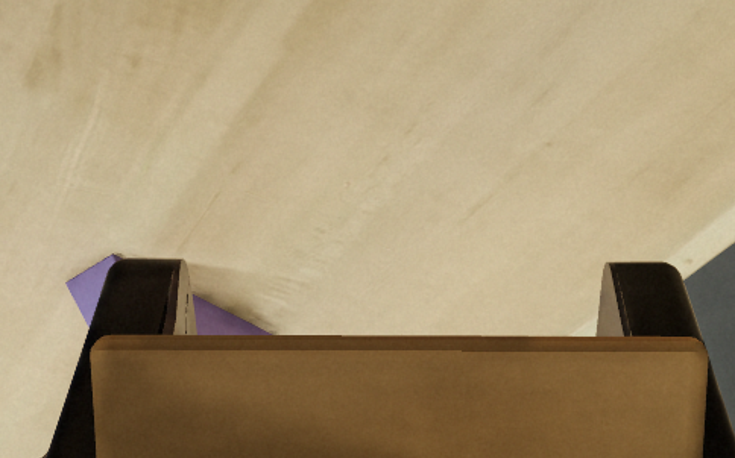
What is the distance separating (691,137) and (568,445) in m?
0.451

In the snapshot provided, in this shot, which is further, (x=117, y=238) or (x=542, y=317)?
(x=542, y=317)

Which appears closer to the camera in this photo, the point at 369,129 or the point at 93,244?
the point at 369,129

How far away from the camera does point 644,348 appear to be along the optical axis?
0.075 metres

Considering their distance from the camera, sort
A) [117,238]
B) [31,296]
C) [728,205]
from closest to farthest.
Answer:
[728,205] < [117,238] < [31,296]

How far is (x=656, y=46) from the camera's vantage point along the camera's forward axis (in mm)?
466

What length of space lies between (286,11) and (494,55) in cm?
7.9

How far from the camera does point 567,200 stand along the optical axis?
547 mm

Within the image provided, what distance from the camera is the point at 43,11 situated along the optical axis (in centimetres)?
46.3

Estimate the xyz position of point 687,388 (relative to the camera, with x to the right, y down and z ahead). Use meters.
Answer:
(0.019, 0.009, 0.075)

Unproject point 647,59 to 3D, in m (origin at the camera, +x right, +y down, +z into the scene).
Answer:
(0.104, -0.063, 0.472)

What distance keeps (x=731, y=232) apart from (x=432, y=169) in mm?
140

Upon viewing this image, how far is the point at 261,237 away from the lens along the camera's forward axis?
0.578 m

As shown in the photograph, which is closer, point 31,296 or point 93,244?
point 93,244

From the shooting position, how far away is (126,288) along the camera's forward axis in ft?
0.383

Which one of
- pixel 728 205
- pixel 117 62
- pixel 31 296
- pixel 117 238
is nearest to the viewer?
pixel 117 62

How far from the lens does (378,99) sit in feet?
1.628

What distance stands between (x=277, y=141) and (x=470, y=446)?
448mm

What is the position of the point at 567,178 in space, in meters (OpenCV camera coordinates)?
(0.084, -0.021, 0.534)

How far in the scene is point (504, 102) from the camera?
0.495 metres

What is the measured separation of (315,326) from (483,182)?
0.477 feet

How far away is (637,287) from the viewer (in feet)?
0.381

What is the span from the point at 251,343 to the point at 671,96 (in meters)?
0.435
